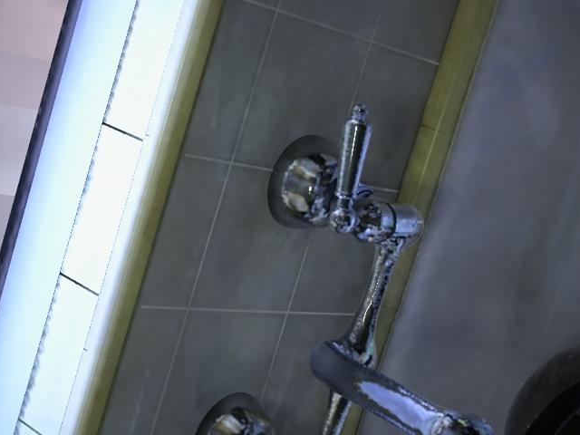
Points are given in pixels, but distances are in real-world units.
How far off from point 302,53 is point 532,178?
286 mm

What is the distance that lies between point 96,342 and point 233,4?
0.244 metres

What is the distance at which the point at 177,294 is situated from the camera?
0.866 meters

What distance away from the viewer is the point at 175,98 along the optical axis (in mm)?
812

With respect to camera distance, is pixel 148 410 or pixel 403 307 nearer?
pixel 148 410

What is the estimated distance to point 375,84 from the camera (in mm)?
954

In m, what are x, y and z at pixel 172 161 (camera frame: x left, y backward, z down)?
(0.078, -0.826, -0.037)

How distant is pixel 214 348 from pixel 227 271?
61mm

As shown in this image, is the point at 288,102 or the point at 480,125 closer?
the point at 288,102

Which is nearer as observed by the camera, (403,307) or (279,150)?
(279,150)

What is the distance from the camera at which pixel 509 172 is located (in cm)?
105.2

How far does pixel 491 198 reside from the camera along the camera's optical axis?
1.050 metres

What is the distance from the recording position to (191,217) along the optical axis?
33.55 inches

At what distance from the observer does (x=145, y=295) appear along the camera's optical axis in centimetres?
84.4

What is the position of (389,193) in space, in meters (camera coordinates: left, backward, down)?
(-0.081, -1.013, -0.020)

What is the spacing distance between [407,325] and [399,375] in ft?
0.148

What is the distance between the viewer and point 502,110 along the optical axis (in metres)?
1.028
